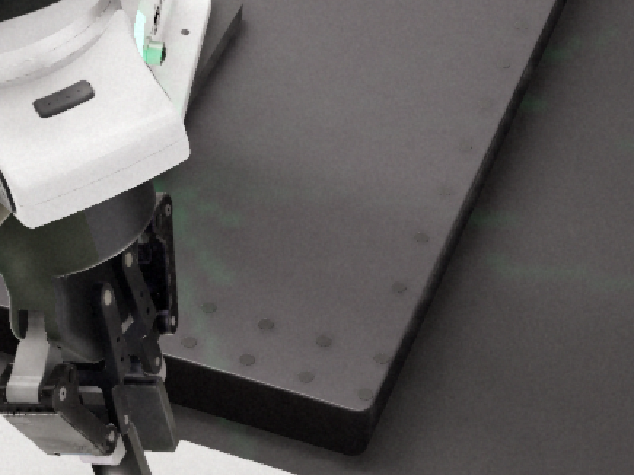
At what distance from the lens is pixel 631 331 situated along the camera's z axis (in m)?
1.25

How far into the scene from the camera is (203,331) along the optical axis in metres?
1.17

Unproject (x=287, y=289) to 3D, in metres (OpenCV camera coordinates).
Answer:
(-0.016, 0.028, 1.198)

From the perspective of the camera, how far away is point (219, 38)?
1345mm

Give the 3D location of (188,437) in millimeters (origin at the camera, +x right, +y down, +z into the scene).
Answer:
(-66, 103, 1153)

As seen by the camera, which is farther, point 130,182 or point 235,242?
point 235,242

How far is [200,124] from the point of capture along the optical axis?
1.30 meters

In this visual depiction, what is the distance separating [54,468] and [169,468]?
5.2cm

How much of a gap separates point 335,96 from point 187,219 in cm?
14.8

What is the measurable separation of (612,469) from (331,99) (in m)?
0.30

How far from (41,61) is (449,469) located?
1.461 feet

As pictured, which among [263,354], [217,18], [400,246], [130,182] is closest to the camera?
[130,182]

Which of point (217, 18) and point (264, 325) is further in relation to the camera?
point (217, 18)

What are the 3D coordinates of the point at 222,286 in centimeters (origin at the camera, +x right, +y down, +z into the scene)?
(-5.0, 2.6, 119.5)

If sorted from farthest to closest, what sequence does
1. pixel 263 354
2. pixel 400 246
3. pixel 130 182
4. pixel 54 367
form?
1. pixel 400 246
2. pixel 263 354
3. pixel 54 367
4. pixel 130 182

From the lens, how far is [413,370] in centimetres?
120.6

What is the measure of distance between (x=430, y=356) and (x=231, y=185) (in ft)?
0.49

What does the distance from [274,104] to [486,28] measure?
16.2 centimetres

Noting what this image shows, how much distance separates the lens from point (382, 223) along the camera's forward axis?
4.091 feet

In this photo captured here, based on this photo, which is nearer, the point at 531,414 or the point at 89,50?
the point at 89,50

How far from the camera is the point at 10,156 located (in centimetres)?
75.9

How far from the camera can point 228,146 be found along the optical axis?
128.7 cm

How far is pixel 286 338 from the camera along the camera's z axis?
1.17m
